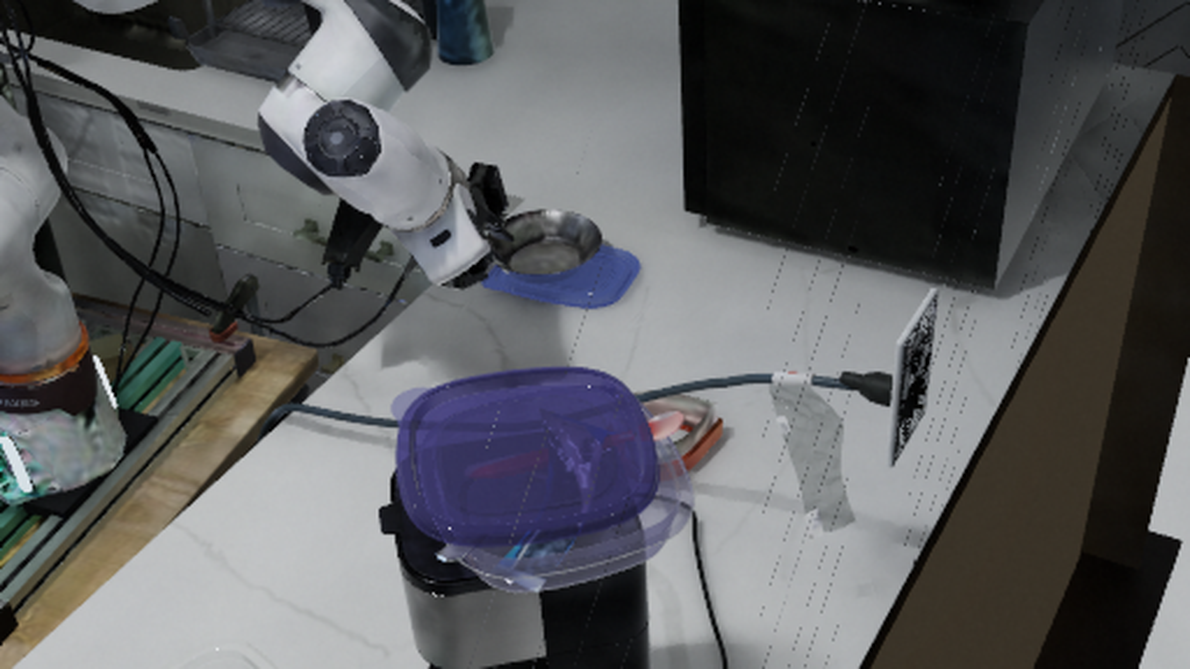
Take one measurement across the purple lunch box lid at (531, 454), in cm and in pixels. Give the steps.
True span ≈ 17.1 cm
Endpoints: (397, 477), (652, 435)
Apparent span = √((652 − 397)² + (477 − 435)²) = 258 px
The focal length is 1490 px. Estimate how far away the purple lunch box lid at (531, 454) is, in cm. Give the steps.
Distance = focal length × true span ÷ apparent span = 1490 × 17.1 ÷ 258 = 98.8 cm
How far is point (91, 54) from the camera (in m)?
2.23
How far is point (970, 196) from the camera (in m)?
1.54
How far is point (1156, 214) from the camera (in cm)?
214.3
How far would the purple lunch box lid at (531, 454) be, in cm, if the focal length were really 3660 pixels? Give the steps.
Distance = focal length × true span ÷ apparent span = 3660 × 17.1 ÷ 258 = 242.6 cm
